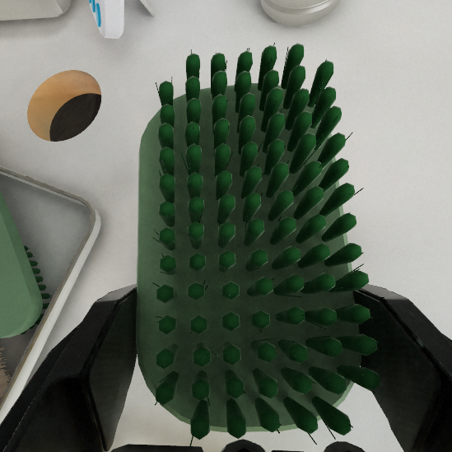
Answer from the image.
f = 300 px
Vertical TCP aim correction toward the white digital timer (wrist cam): Up
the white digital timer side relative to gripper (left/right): Left
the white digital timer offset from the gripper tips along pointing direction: 0.134 m
